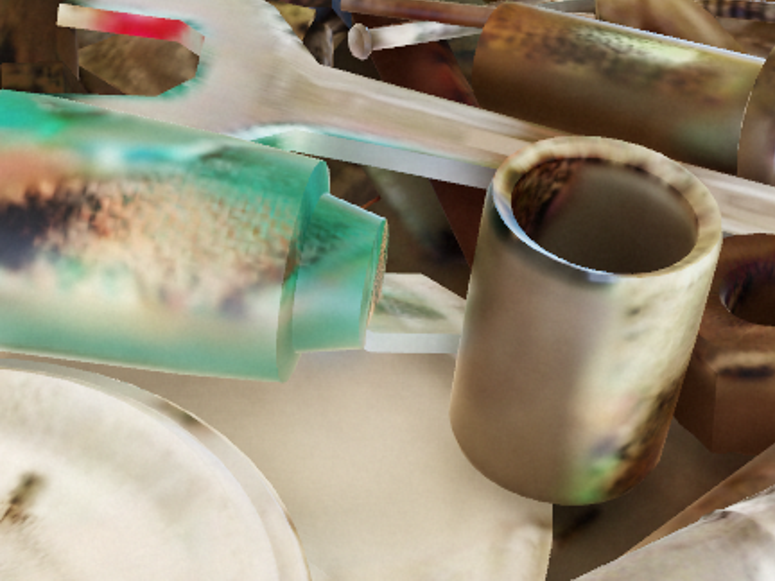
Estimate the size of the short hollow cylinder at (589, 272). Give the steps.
Actual size ≈ 4.5 cm
Edge pixels: (528, 498), (625, 141)
Size in pixels = √((625 - 528)² + (498 - 141)²) = 370 px
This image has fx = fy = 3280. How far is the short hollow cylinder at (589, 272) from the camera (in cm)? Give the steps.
Distance = focal length · actual size / size in pixels = 3280 · 4.5 / 370 = 39.9 cm
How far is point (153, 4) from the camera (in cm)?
44.8
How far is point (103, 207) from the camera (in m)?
0.400
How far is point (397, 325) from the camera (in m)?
0.415
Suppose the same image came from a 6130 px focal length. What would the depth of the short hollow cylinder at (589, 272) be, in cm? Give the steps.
Distance = focal length · actual size / size in pixels = 6130 · 4.5 / 370 = 74.6 cm
